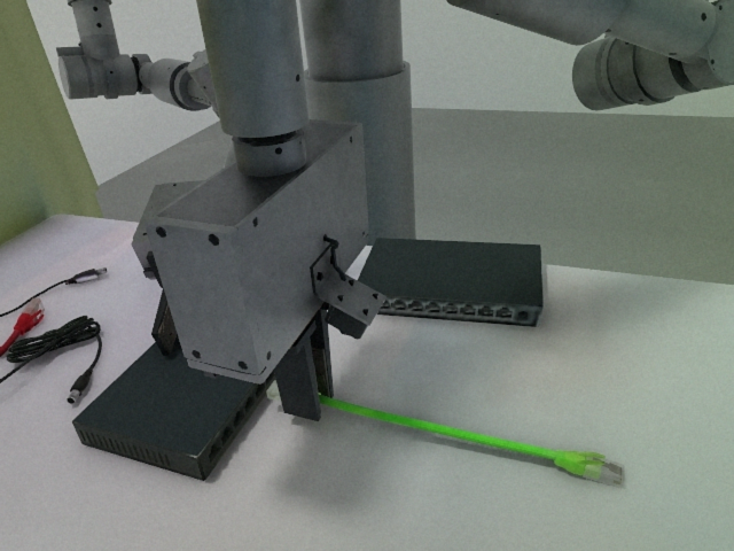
How far away does the black network switch at (498, 276) sit from the point where this was shot?
Answer:
Approximately 47.4 centimetres.
Check if the spot at (224, 336) is closer to camera than the spot at (359, 169).
Answer:
Yes.
the depth at the spot at (510, 299)?
Answer:
Approximately 44.5 centimetres.
Identify the one closer to the camera: the green network cable at (350, 408) or the spot at (517, 247).
Answer:
The green network cable at (350, 408).
Looking at this photo, what's the depth of the spot at (649, 88)?
Answer:
Approximately 43.3 centimetres.
How far is the spot at (252, 4) from me, looking through this camera?
Answer:
Approximately 22.8 centimetres.
Guess how far the spot at (326, 392) is from the lens.
Answer:
Approximately 37.7 centimetres.
I need the actual distance from the black network switch at (498, 276) to the green network cable at (350, 408), not the on-screen one.
Answer:
Approximately 18.7 centimetres.
